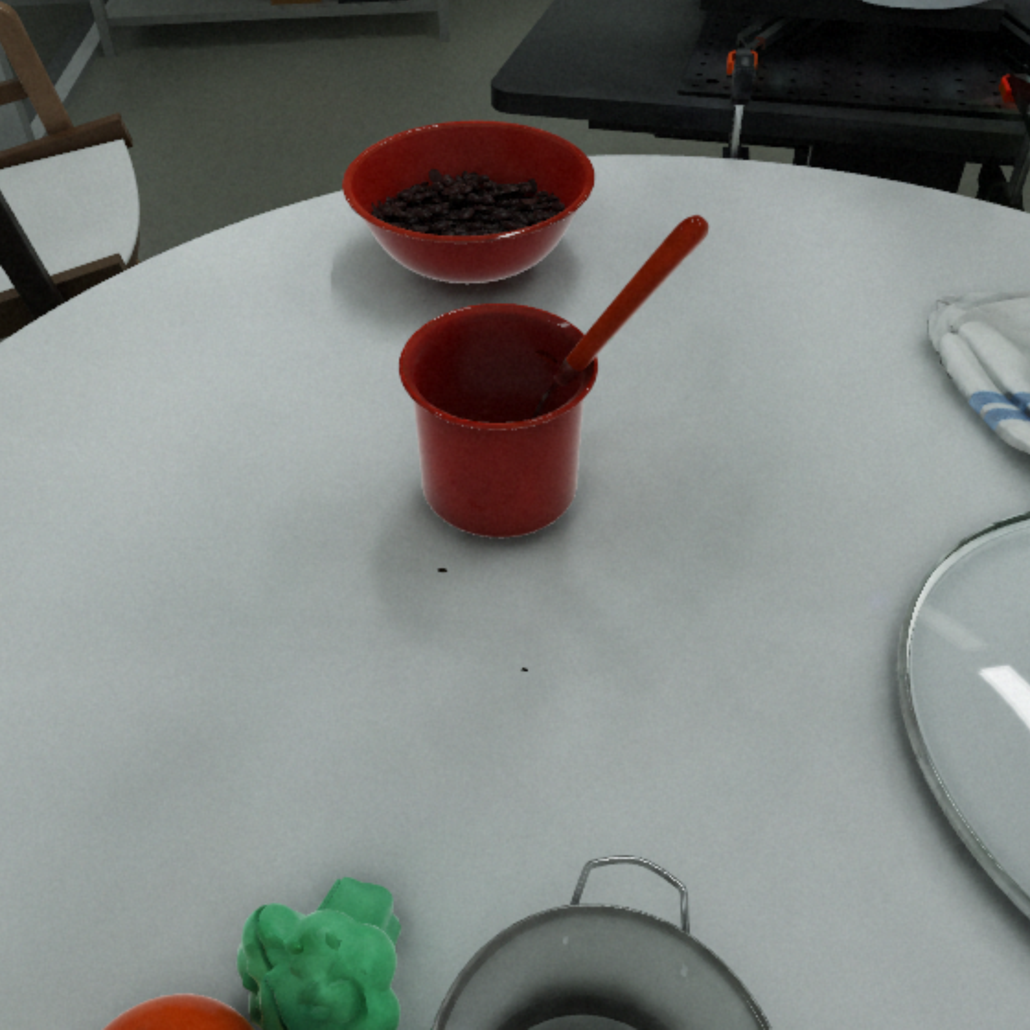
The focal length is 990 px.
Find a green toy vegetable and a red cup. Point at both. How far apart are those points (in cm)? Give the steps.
Green toy vegetable: at (328, 944), depth ≈ 29.7 cm
Red cup: at (508, 488), depth ≈ 45.6 cm
Difference in the image plane ≈ 14.4 cm
Depth difference = 45.6 − 29.7 = 15.9 cm
Distance = √(difference in the image plane² + depth difference²) = √(14.4² + 15.9²) = 21.5 cm
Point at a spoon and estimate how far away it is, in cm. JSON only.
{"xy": [624, 300], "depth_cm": 42.0}
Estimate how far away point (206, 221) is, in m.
2.219
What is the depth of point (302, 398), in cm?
56.9
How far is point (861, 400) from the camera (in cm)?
55.1
